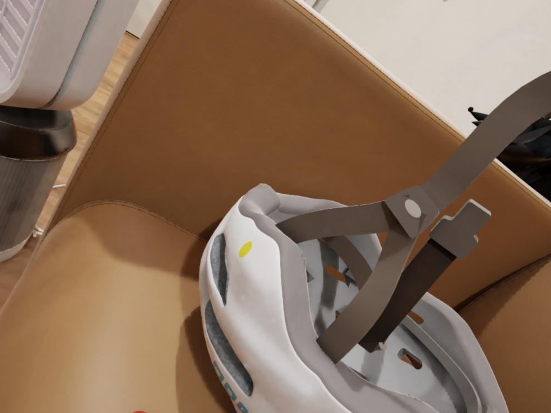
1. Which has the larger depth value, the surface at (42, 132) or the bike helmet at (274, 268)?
the surface at (42, 132)
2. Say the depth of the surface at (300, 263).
226 mm
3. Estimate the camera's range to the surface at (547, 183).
622 mm
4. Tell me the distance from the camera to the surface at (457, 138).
403 mm
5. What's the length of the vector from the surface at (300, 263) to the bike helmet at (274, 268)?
18 mm
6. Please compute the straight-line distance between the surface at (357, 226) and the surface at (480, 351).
186 mm
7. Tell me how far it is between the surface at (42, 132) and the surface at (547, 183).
782 mm
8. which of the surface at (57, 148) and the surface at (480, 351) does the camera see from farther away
the surface at (57, 148)
